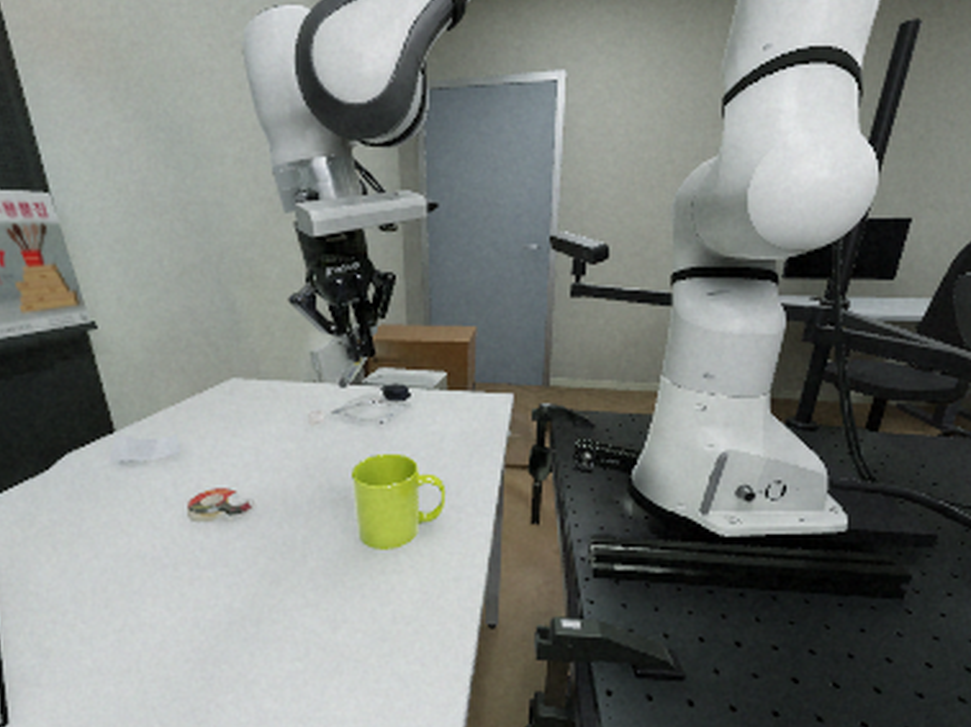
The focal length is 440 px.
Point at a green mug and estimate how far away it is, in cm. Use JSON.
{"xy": [389, 476], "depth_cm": 62.4}
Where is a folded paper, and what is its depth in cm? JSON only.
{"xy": [152, 450], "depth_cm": 79.9}
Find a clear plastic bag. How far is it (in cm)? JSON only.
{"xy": [386, 409], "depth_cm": 98.7}
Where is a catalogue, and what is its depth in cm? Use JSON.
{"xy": [19, 227], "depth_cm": 94.1}
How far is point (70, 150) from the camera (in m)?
1.077
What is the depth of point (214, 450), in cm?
82.5
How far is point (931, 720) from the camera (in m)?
0.324
